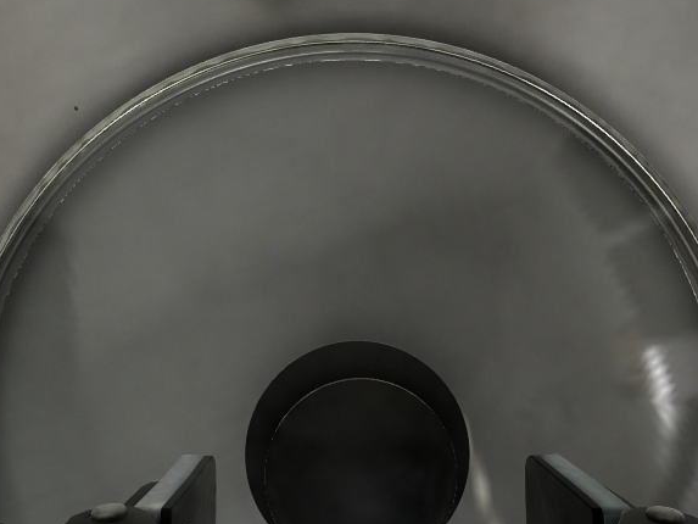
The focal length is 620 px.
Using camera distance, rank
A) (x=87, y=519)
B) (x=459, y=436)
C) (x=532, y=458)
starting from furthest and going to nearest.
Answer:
1. (x=459, y=436)
2. (x=532, y=458)
3. (x=87, y=519)

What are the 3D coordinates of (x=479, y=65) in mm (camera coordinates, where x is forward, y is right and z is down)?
(194, 41, -62)

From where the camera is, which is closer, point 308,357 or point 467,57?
point 308,357

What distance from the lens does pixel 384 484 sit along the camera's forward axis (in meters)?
0.141

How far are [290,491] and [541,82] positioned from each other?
0.460 feet

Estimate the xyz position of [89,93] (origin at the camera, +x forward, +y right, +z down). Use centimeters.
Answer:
(20.2, -8.5, -5.5)

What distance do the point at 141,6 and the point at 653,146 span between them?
176 millimetres

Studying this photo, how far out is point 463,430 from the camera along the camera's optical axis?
0.554ft

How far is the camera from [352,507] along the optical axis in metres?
0.140

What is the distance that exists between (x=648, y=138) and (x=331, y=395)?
14.0 cm

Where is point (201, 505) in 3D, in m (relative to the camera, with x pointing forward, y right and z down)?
(0.122, -0.029, 0.048)

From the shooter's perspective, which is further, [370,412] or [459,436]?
[459,436]

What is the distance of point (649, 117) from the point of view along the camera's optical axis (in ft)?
0.681

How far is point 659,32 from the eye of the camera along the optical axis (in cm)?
20.8

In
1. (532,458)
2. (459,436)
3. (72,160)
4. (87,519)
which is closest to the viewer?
(87,519)

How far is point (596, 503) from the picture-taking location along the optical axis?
0.344ft

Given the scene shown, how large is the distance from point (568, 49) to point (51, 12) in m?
0.172

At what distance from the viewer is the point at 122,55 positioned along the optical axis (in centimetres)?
20.3

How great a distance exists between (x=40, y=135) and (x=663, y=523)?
0.655 feet

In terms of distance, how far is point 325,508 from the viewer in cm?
14.1

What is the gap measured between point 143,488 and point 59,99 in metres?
0.137

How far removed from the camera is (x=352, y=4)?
205 mm
